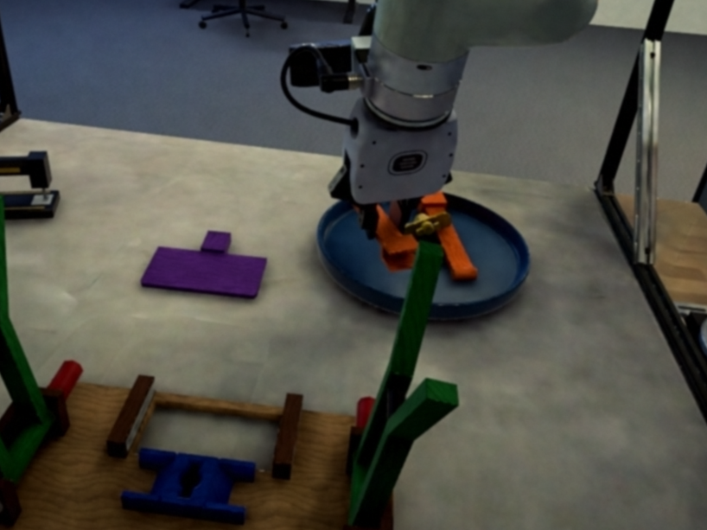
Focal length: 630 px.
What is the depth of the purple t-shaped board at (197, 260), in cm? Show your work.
Real size ≈ 12.9 cm
Edges: (153, 256), (265, 268)
Size in the image = √((265 - 153)² + (268 - 256)²) = 113 px
Depth = focal length · real size / size in the image = 630 · 12.9 / 113 = 71.9 cm
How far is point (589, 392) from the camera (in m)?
0.590
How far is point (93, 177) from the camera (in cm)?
88.7
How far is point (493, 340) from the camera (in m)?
0.646
